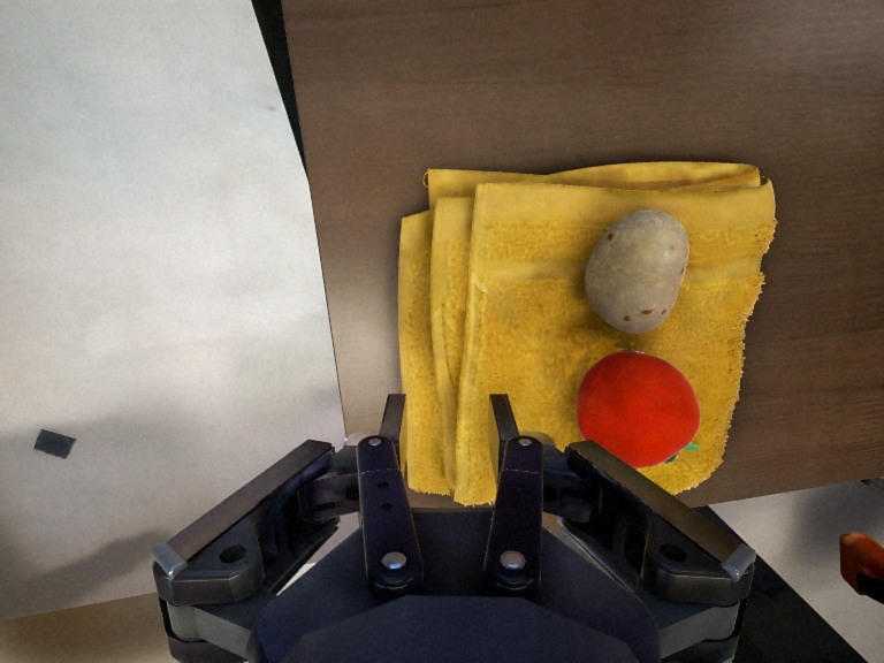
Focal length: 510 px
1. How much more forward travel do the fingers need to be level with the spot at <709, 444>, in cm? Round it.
6 centimeters
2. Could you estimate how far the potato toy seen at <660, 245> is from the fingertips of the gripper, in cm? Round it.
11 centimeters
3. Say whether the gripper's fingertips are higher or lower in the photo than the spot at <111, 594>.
higher
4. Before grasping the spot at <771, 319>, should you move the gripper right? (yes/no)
yes
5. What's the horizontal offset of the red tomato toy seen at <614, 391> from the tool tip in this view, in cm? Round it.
right 7 centimeters
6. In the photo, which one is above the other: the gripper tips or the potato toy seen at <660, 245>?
the potato toy seen at <660, 245>
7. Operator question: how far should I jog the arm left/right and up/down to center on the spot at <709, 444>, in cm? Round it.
right 15 centimeters / down 5 centimeters
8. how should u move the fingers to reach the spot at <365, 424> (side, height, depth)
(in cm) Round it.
left 4 centimeters / down 3 centimeters / forward 6 centimeters
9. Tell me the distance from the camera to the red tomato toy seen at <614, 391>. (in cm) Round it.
22 centimeters
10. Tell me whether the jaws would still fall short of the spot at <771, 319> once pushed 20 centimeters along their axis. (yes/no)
no
